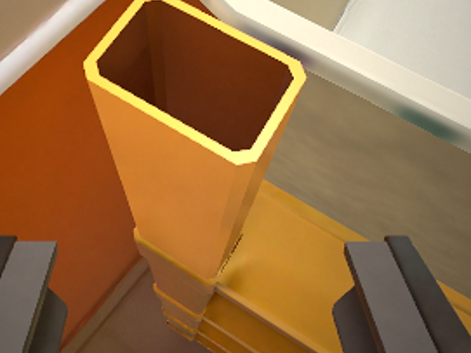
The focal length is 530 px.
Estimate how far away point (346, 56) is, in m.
0.096
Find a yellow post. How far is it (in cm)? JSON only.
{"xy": [211, 119], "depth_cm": 12.7}
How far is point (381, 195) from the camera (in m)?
0.156
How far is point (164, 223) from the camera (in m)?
0.152
